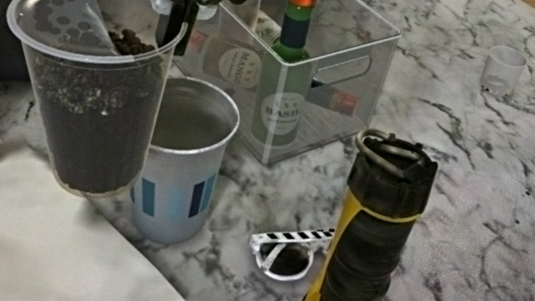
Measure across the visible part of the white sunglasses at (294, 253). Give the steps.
True span ≈ 3.9 cm
Edges: (292, 232), (297, 279)
Span in the image = √((297 − 292)² + (279 − 232)²) = 47 px
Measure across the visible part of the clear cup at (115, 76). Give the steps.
True span ≈ 8.3 cm
Edges: (35, 101), (171, 60)
Span in the image = √((171 − 35)² + (101 − 60)²) = 142 px
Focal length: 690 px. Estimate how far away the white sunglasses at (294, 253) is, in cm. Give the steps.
Distance from the camera = focal length × true span / span in the image = 690 × 3.9 / 47 = 57.3 cm
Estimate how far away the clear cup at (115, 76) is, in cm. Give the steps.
Distance from the camera = focal length × true span / span in the image = 690 × 8.3 / 142 = 40.3 cm
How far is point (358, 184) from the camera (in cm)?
41.5
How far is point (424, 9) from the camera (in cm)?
102.4
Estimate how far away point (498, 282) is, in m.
0.61
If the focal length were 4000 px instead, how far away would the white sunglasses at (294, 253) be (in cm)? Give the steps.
Distance from the camera = focal length × true span / span in the image = 4000 × 3.9 / 47 = 331.9 cm
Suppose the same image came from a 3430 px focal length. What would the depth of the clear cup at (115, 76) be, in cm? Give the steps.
Distance from the camera = focal length × true span / span in the image = 3430 × 8.3 / 142 = 200.5 cm
